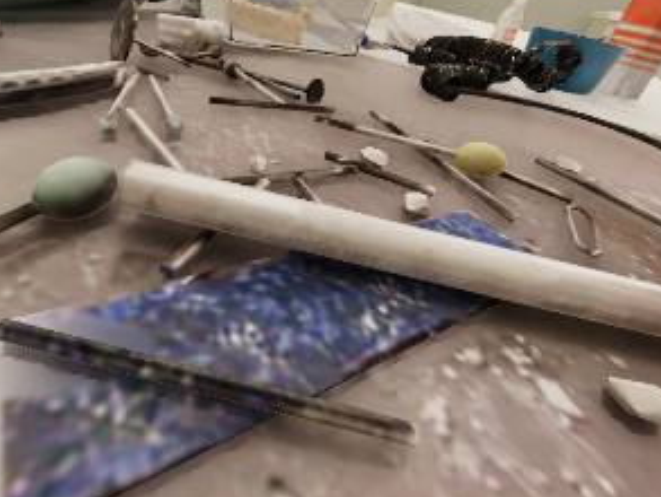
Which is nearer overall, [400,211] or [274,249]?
[274,249]

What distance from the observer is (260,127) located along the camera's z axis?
0.337 feet

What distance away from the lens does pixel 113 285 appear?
1.90 inches

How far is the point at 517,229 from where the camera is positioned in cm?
9.1

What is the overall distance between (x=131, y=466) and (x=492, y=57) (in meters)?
0.25

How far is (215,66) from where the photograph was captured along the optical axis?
0.13 meters

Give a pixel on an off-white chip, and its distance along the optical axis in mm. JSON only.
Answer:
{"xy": [639, 398], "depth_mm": 54}

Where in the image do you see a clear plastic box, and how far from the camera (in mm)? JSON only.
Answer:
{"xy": [271, 1], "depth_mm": 165}

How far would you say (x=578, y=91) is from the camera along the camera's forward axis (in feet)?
0.89

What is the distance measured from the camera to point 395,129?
0.392 feet

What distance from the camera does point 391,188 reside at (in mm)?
92

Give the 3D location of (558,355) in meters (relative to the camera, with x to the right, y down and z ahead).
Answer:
(0.034, 0.016, 0.061)

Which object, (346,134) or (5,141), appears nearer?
(5,141)

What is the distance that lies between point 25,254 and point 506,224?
3.78 inches

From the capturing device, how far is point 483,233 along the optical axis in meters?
0.08

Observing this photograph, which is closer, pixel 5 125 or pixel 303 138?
pixel 5 125

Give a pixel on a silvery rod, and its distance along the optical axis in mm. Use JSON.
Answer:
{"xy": [163, 199], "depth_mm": 52}

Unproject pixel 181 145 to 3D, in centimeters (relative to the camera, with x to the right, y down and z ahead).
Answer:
(-3.7, -2.6, 8.3)

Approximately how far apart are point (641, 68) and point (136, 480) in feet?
1.28

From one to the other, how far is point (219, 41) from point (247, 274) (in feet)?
0.49
